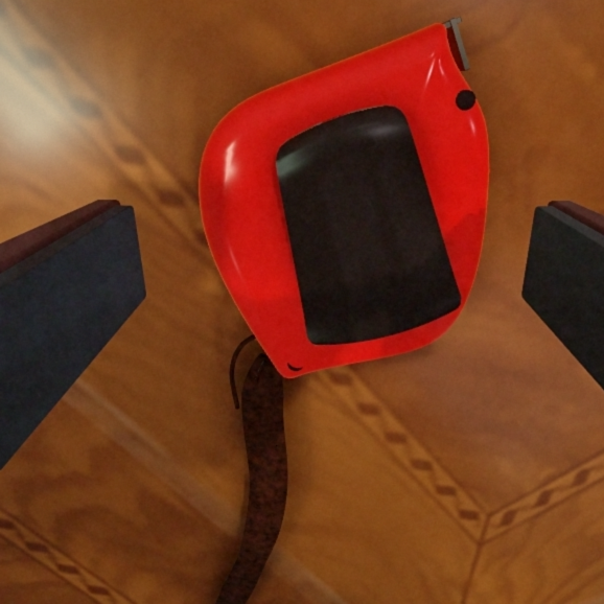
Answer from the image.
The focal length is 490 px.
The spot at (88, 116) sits 85 mm from the gripper's fingertips.
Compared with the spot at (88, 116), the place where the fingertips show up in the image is lower.
